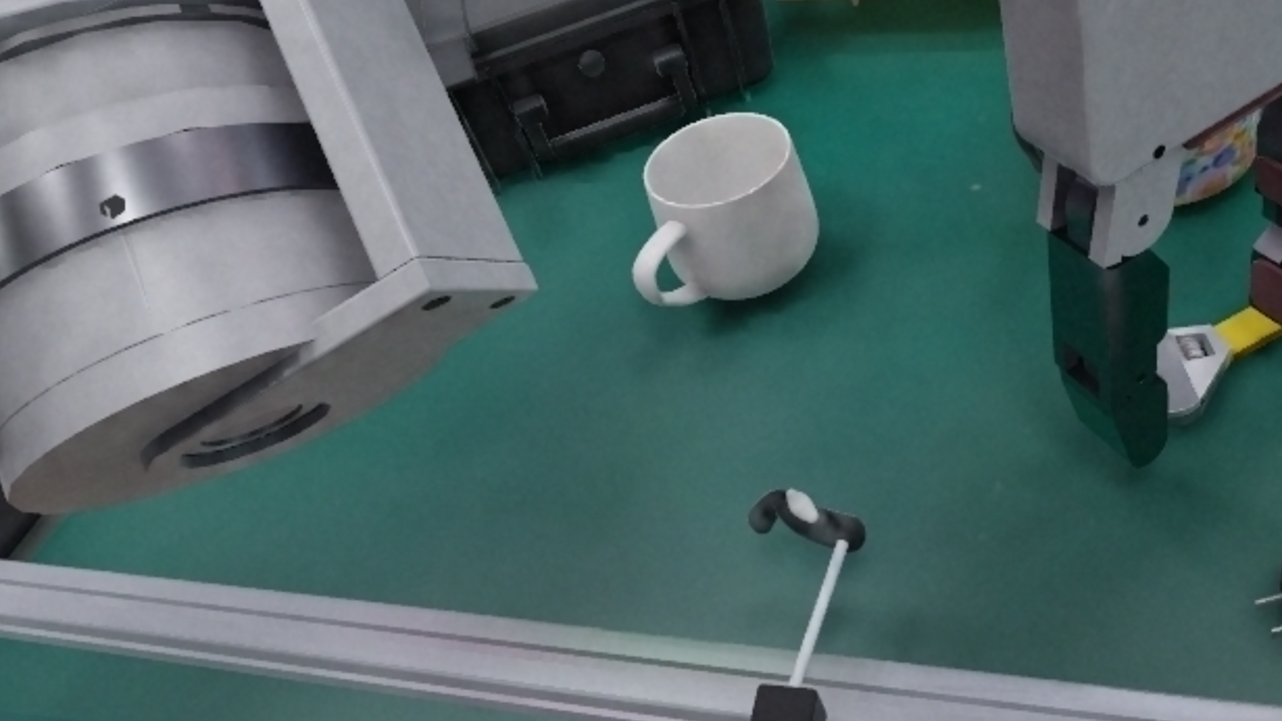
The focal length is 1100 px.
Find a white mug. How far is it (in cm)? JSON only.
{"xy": [718, 184], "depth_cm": 68.7}
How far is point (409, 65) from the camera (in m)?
0.225
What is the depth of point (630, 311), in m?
0.673
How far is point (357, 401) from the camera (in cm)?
23.7
